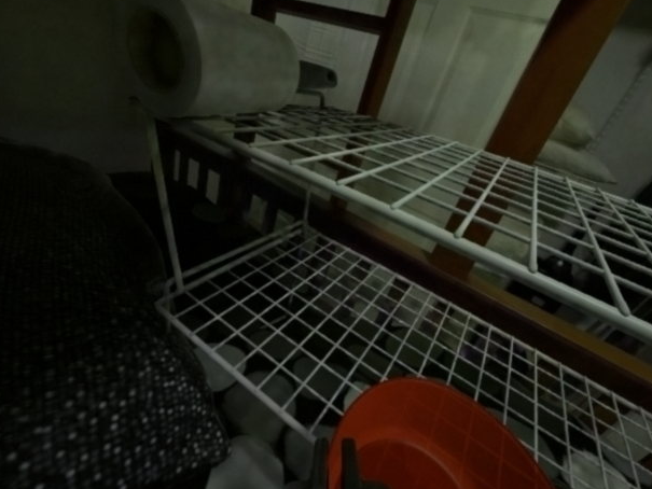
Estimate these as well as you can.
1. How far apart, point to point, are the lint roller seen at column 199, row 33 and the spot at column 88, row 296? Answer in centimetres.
Straight line: 28.1cm.
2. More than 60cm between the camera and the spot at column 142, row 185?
yes
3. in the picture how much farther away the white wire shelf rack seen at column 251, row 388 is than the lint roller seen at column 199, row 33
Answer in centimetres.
10.2cm.
